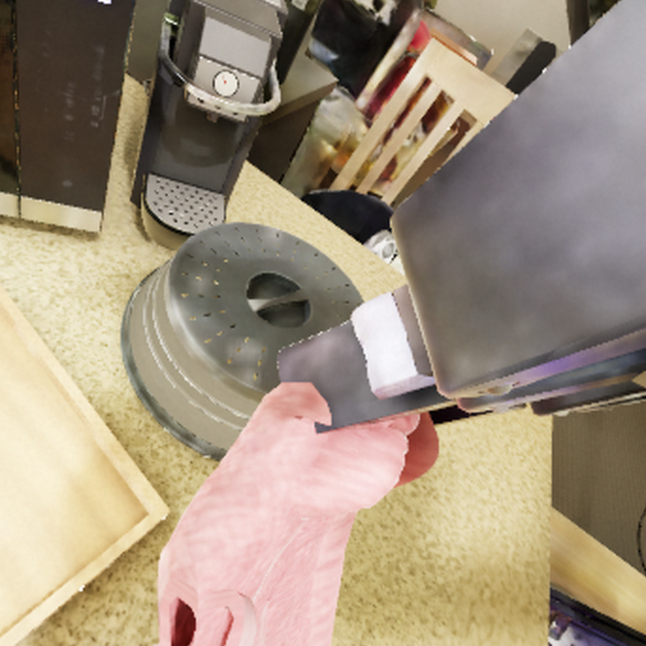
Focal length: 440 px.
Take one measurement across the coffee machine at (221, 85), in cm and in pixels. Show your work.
Real span ≈ 12.3 cm
Opposite edges: (152, 71), (280, 98)
Span in pixels = √((280 - 152)² + (98 - 71)²) = 131 px
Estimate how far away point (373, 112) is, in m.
1.708
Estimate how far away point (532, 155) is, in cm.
4.4
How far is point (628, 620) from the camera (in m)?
0.628
